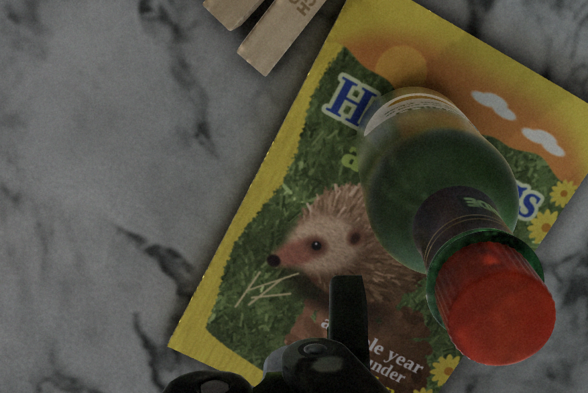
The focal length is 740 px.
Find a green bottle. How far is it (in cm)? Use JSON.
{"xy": [412, 150], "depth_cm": 22.0}
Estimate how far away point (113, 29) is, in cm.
31.1
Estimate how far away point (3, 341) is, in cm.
36.0
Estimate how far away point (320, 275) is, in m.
0.342
